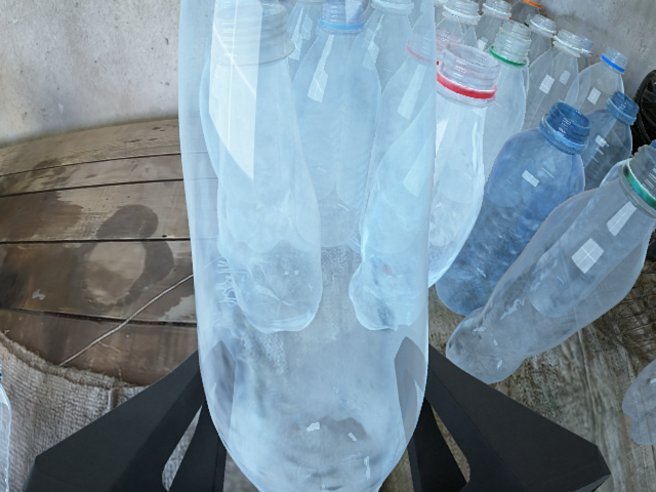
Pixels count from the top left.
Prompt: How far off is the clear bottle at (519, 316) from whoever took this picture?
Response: 6.6in

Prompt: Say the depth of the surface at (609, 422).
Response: 8.8in

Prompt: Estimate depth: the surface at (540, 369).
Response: 10.4in

